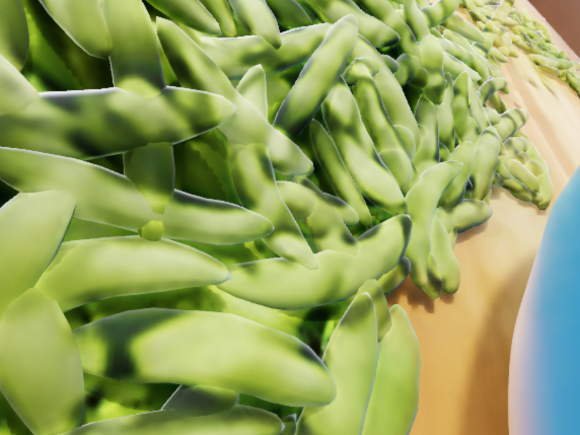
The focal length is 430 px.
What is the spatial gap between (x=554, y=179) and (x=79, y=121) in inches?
10.73

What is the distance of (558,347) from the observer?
8.1 cm

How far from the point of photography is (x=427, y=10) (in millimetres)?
194

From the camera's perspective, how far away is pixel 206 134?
0.094 m

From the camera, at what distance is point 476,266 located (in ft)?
0.519

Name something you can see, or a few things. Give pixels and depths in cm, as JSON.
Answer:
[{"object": "pod", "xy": [142, 62], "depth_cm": 7.6}]

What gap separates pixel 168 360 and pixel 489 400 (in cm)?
9.7

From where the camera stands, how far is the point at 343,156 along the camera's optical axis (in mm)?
131

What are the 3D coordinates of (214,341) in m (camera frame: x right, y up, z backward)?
(-0.012, -0.020, -0.074)

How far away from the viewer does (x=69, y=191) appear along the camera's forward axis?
0.217 feet

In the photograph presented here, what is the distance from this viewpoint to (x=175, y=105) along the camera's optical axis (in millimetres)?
77

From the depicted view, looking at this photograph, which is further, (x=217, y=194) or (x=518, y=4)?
(x=518, y=4)

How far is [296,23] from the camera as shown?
0.448 feet

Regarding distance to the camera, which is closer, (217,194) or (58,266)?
(58,266)

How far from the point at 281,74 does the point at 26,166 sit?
0.266ft

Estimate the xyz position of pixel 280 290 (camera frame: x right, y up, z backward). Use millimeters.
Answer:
(-2, -16, -95)

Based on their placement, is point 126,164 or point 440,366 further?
point 440,366

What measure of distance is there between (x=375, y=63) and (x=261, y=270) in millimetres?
94
